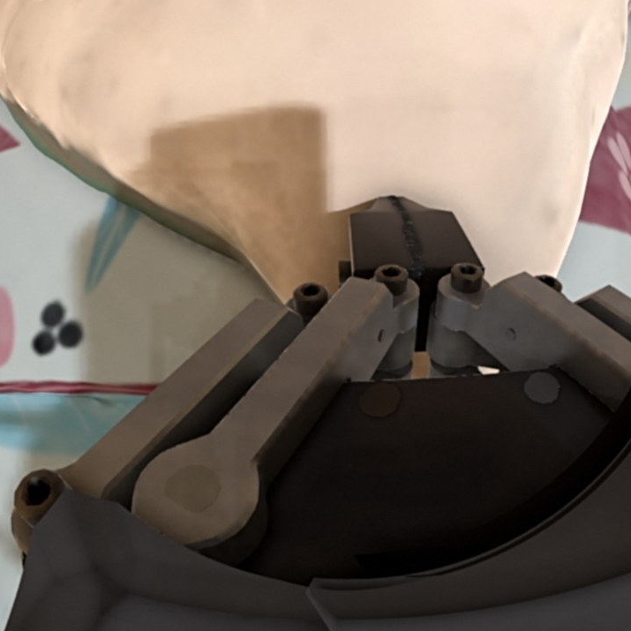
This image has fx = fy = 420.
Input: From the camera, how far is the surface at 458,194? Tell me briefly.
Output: 110mm, roughly.
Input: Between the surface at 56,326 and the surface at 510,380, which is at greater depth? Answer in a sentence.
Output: The surface at 56,326 is the more distant one.
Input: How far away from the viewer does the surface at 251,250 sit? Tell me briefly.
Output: 140mm or so.
